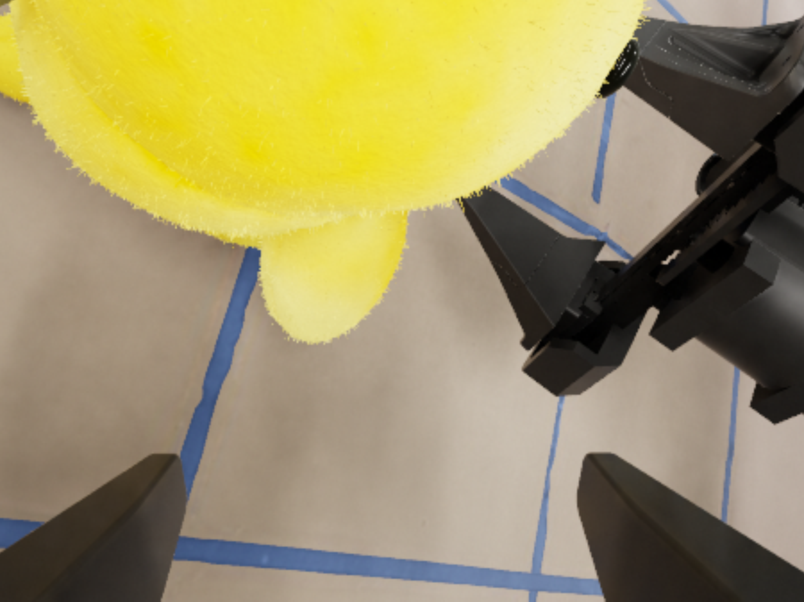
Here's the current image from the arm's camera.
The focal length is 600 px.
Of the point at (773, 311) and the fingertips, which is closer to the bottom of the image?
the fingertips
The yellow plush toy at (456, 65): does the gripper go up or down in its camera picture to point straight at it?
up
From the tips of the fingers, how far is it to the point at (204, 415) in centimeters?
20
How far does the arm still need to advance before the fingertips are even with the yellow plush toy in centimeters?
2
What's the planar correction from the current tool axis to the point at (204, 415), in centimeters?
left: 8; down: 11
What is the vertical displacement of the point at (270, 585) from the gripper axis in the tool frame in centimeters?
down: 19
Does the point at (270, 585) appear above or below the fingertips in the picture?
below
